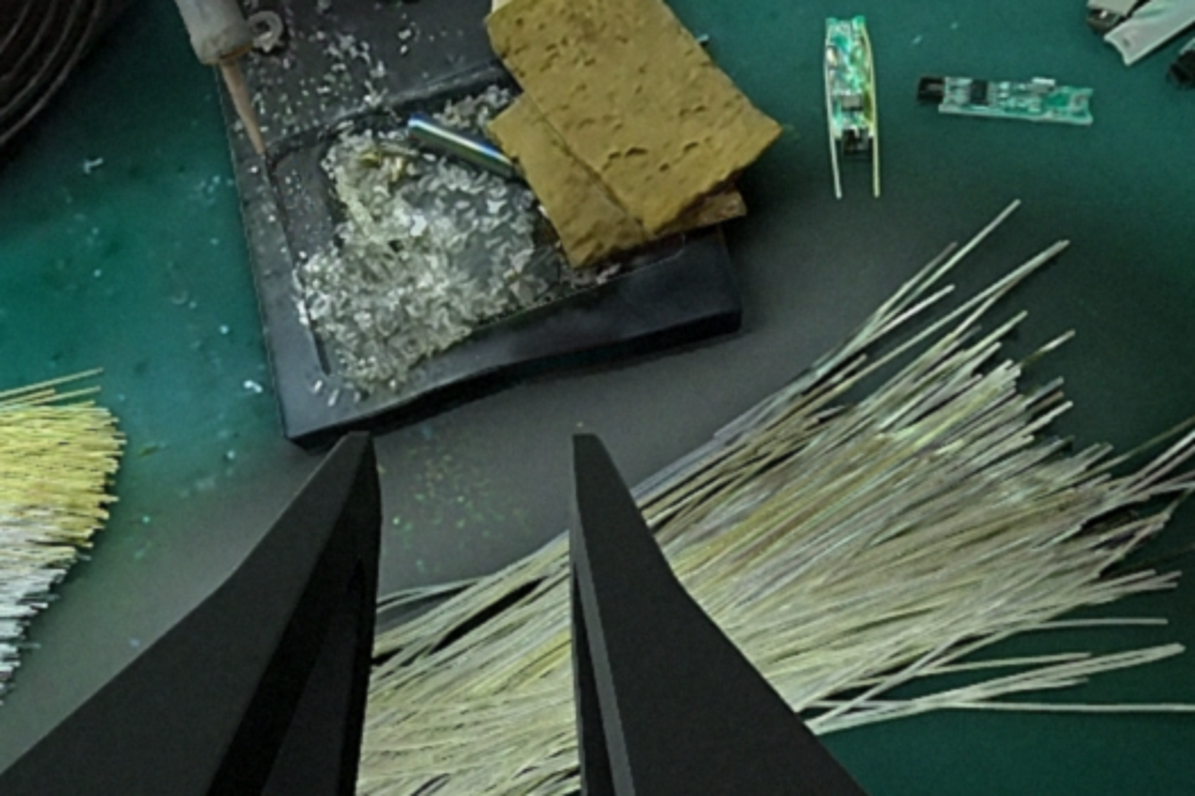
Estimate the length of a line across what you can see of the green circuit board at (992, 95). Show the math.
True size ≈ 3.6 cm
Endpoints: (916, 89), (1088, 103)
Size in pixels = √((1088 - 916)² + (103 - 89)²) = 173 px
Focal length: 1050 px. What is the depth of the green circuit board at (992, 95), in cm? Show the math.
Depth = focal length × true size / size in pixels = 1050 × 3.6 / 173 = 21.8 cm
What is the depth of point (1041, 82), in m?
0.23
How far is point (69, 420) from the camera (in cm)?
23.8
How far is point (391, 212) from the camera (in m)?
0.23
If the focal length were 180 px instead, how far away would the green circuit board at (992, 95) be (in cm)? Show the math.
Depth = focal length × true size / size in pixels = 180 × 3.6 / 173 = 3.7 cm
